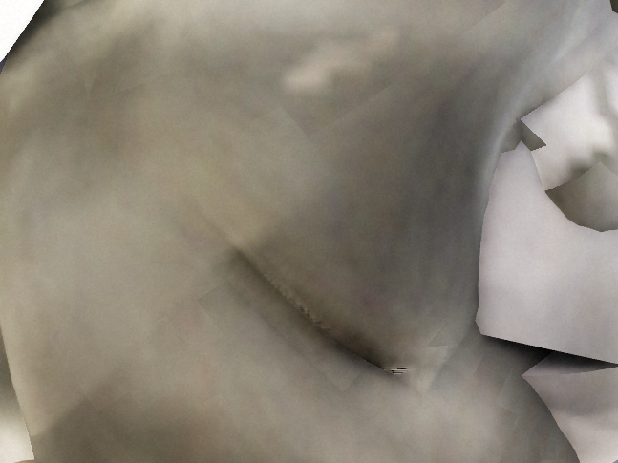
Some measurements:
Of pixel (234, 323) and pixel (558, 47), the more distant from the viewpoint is pixel (558, 47).
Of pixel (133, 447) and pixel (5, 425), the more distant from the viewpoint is pixel (5, 425).
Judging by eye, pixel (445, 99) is 11 centimetres from the camera.
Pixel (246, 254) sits 10 centimetres from the camera.
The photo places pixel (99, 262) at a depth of 11 centimetres.
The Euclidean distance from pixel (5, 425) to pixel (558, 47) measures 11 centimetres.
